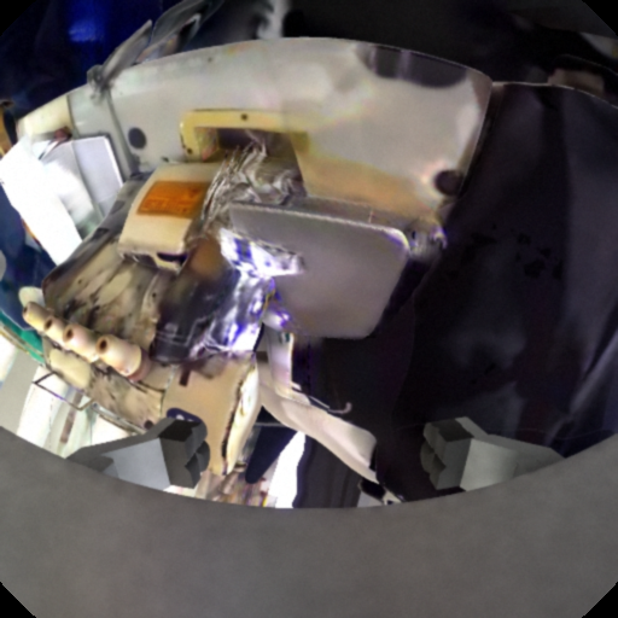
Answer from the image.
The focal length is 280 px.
Estimate depth: pixel (589, 345). No need to be exact. Reply in plain English.
It's 0.20 meters away.
Now determine: pixel (549, 394) or pixel (537, 222), which is farther from the camera? Reply in plain English.
Pixel (549, 394).
Need the closer of pixel (22, 432) and pixel (516, 315) to the camera. Reply in plain English.
That's pixel (516, 315).
Say whether pixel (263, 266) sits closer to the lens than pixel (460, 30) does.
Yes.
Taking depth into account, what's the distance between pixel (549, 394) and pixel (537, 222)? No need to be exact. Reply in plain English.
Around 0.18 meters.
Estimate the distance that separates pixel (589, 345) and pixel (263, 266). No need to be exact. Reply in plain English.
That's roughly 0.36 meters.
